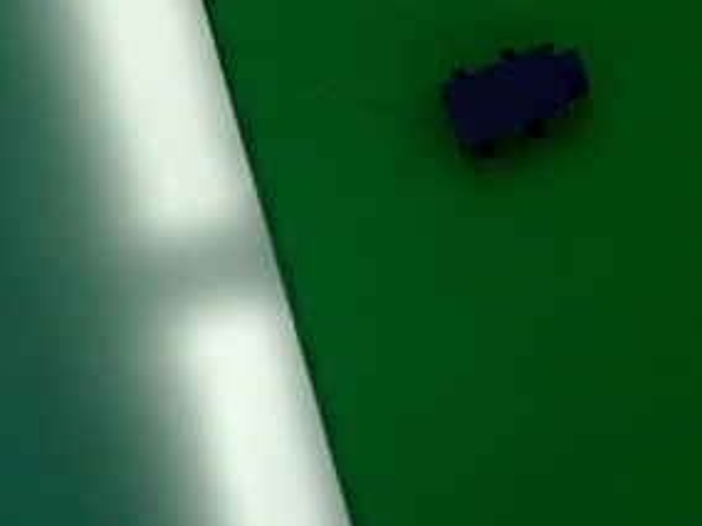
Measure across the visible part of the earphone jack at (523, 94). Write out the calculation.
Physical size ≈ 1.3 cm
Edge pixels: (450, 123), (585, 71)
Size in the image = √((585 - 450)² + (123 - 71)²) = 145 px
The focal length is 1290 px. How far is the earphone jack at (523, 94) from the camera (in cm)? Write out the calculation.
Distance = focal length × physical size / size in the image = 1290 × 1.3 / 145 = 11.6 cm
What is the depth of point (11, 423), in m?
0.121
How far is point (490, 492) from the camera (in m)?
0.124
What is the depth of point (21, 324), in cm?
12.1
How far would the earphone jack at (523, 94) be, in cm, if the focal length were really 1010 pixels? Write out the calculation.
Distance = focal length × physical size / size in the image = 1010 × 1.3 / 145 = 9.1 cm
